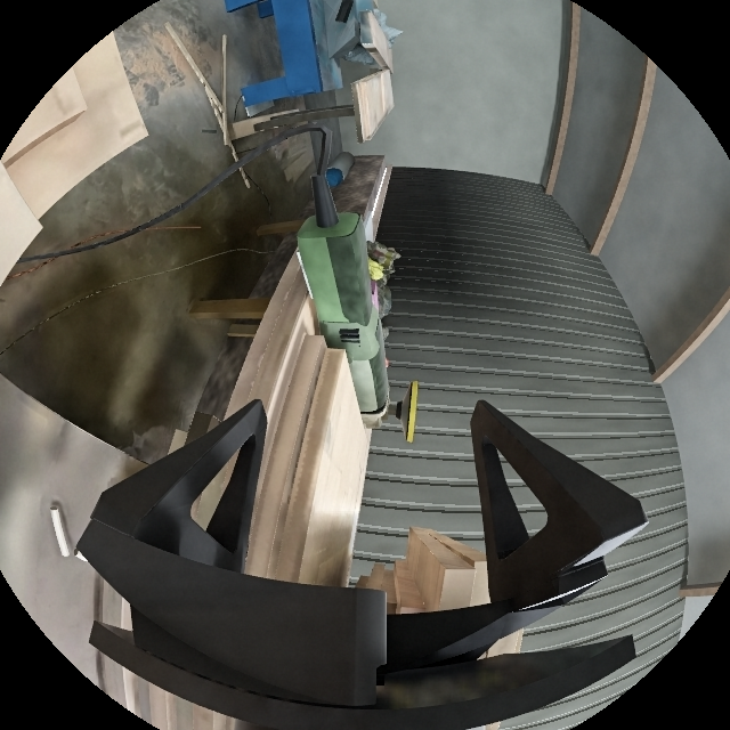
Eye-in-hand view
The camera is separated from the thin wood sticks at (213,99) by 878 mm.
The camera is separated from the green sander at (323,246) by 194 mm.
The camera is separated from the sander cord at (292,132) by 137 mm.
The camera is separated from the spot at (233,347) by 1512 mm.
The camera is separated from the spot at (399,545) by 1070 mm.
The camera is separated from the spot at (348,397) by 283 mm.
